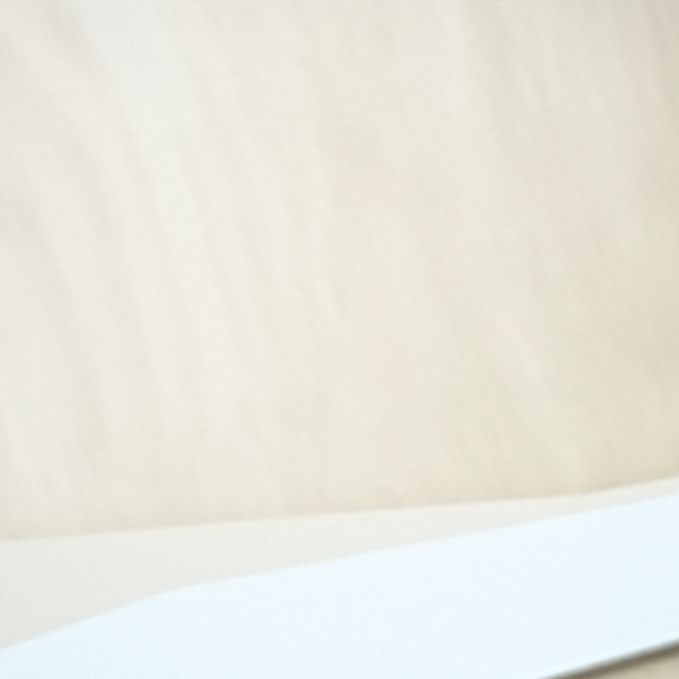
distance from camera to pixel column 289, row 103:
109.5 centimeters
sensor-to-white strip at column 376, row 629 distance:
99.8 centimeters
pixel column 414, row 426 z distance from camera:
103.6 centimeters
